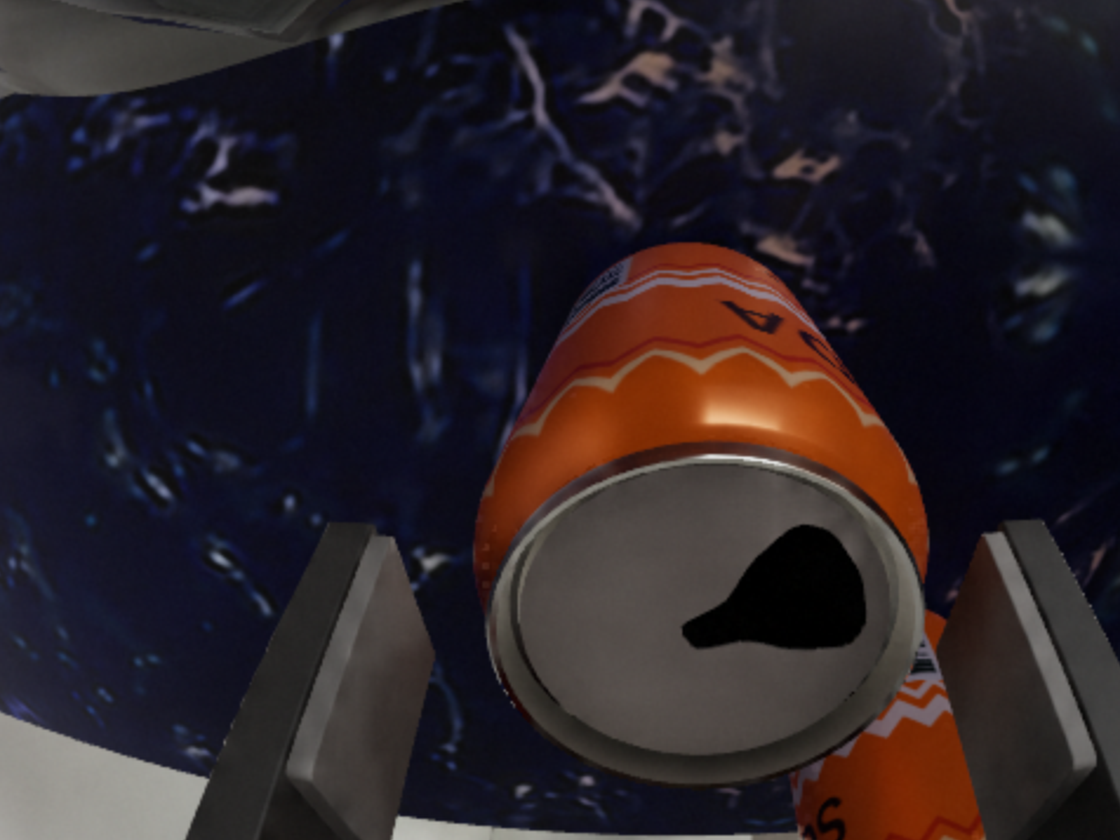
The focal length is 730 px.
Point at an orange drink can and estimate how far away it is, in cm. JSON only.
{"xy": [660, 502], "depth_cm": 8.4}
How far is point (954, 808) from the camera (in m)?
0.140
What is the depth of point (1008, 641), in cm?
8.0
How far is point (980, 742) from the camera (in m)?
0.085
